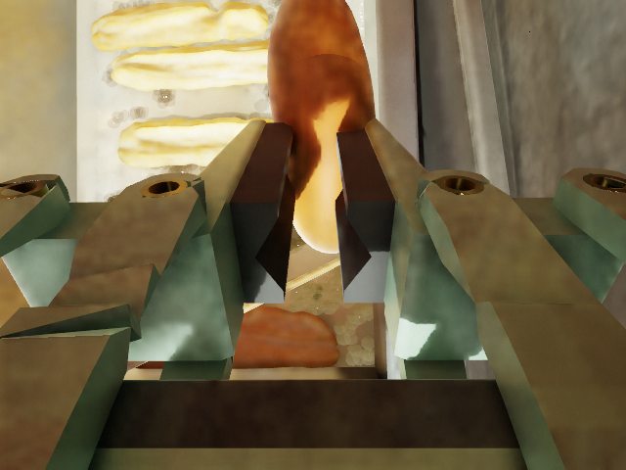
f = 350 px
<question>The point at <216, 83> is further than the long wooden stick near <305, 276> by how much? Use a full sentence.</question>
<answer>The extra depth of the point at <216, 83> over the long wooden stick near <305, 276> is 16.6cm.</answer>
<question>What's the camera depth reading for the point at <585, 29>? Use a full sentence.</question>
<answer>The point at <585, 29> has a depth from the camera of 21.8cm.</answer>
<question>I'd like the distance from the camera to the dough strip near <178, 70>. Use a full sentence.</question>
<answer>Relative to the camera, the dough strip near <178, 70> sits at a depth of 52.7cm.</answer>
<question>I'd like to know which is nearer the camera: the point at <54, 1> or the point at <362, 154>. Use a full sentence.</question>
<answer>Looking at the point at <54, 1> and the point at <362, 154>, the camera sits closer to the point at <362, 154>.</answer>
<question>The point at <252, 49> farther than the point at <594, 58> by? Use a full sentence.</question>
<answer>Measured from the camera, the point at <252, 49> sits behind the point at <594, 58> by 29.9cm.</answer>
